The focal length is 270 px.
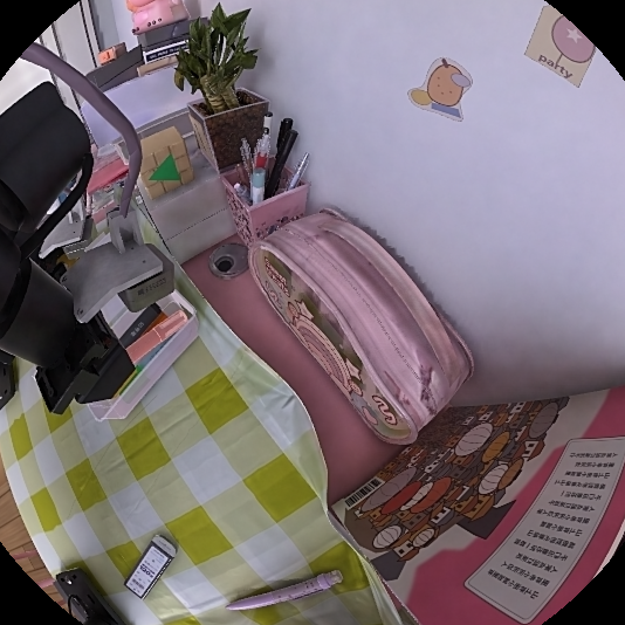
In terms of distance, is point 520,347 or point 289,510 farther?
point 289,510

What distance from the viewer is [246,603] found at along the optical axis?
0.467ft

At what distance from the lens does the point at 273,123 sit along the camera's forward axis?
243 millimetres

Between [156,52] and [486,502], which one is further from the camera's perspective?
[156,52]

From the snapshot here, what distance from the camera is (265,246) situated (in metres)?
0.23

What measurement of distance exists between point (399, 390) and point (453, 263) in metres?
0.10

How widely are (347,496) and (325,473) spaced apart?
52 mm

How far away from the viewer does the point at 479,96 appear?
3.37 inches

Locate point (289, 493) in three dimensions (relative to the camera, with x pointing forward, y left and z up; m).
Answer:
(0.217, 0.022, -0.174)

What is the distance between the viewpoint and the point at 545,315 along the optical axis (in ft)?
0.40

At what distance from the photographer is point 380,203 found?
0.20m

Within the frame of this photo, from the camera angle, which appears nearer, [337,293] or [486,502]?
[486,502]

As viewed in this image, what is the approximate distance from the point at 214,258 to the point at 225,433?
0.21 metres

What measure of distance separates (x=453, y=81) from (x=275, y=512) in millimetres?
353

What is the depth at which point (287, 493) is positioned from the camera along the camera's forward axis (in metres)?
0.22

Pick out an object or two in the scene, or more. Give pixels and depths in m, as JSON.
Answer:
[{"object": "pink pencil case", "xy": [321, 307], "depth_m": 0.230}, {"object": "grey pencil lead case", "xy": [152, 567], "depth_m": 0.153}, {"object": "cube toy", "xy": [177, 171], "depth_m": 0.231}, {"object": "green plant", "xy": [221, 100], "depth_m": 0.198}, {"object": "purple pen", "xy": [247, 603], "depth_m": 0.142}]

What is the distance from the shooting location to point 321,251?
0.22m

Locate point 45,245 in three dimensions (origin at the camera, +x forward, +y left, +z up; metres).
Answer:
(0.195, 0.315, 0.079)
